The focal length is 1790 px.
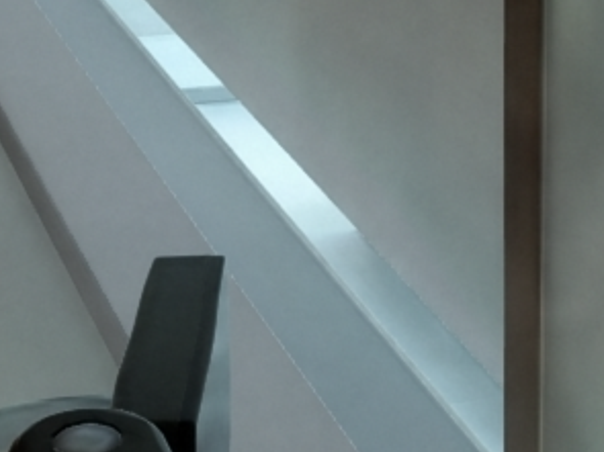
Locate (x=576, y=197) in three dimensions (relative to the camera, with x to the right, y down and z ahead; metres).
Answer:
(0.037, -0.004, 0.238)

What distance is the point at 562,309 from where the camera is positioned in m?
0.24

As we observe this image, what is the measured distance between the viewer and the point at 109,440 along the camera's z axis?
0.435 ft

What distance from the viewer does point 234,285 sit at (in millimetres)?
469

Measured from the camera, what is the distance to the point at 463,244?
0.45 meters

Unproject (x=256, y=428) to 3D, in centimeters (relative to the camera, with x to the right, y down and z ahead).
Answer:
(-1.0, 4.5, 39.9)

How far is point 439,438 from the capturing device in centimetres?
41.8

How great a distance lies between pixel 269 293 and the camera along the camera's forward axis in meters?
0.49

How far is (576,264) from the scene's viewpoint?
241 millimetres

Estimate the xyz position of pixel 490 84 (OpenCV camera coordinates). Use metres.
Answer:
(0.044, -0.033, 0.413)

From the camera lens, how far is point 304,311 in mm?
480

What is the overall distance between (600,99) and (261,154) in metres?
0.82

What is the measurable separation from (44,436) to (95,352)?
1.085 ft

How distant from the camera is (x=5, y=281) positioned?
501mm
